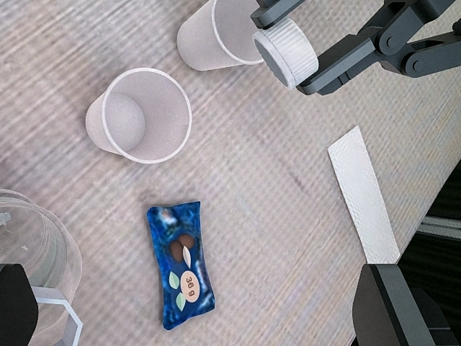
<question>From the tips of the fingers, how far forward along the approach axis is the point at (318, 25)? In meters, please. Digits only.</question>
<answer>0.431</answer>
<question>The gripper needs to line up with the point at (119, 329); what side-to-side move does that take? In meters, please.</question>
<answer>left: 0.092</answer>
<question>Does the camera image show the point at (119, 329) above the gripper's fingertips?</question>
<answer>no</answer>
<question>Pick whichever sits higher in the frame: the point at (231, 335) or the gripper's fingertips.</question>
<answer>the gripper's fingertips</answer>
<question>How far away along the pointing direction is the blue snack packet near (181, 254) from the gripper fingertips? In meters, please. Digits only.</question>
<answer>0.202</answer>
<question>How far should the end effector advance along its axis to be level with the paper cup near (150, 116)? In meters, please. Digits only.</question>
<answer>0.250</answer>
